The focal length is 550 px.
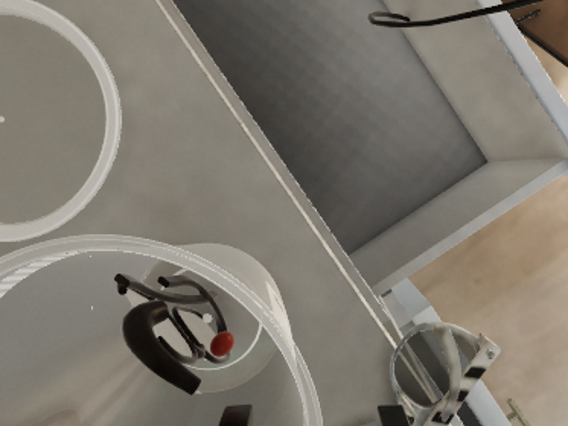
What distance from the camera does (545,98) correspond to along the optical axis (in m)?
0.485

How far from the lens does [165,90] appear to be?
0.275m

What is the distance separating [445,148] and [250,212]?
532 mm

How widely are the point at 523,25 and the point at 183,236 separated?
27.05 inches

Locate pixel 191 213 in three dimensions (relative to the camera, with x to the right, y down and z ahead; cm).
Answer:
(-4.7, 0.0, 28.0)

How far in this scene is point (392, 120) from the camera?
747 millimetres

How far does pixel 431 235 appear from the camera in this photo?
568 mm

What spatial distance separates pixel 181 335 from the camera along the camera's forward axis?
21.3 centimetres

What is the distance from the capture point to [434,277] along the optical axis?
35.06 inches

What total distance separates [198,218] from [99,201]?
0.164ft

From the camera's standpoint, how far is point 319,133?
29.65 inches

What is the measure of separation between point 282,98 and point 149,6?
488mm

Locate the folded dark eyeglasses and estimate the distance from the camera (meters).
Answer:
(180,333), 0.213 meters

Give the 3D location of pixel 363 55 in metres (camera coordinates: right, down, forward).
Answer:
(0.108, -0.215, 0.742)

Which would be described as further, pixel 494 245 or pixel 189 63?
pixel 494 245

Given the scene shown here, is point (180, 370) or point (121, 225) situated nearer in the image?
point (180, 370)

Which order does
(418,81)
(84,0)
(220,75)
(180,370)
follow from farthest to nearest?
(418,81) → (220,75) → (84,0) → (180,370)

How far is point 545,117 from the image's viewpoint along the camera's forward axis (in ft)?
1.635
